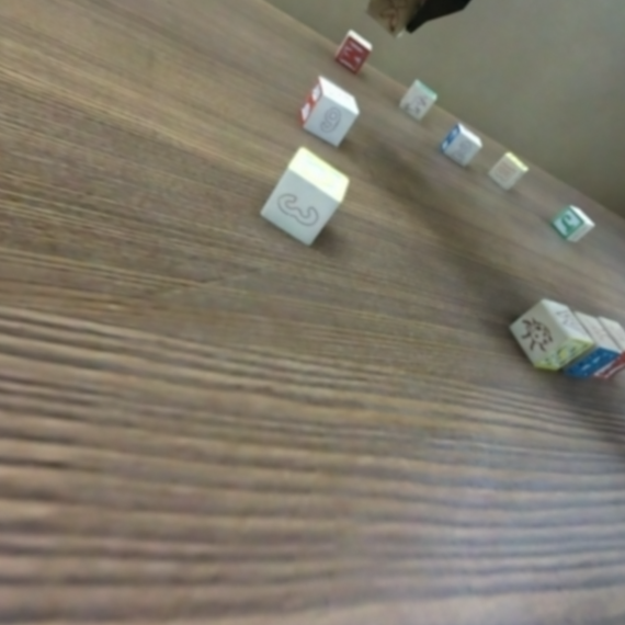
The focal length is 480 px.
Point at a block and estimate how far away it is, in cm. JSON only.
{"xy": [317, 194], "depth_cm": 22.8}
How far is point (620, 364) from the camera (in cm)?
33.4
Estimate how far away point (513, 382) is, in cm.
27.0
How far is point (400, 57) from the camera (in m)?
0.634
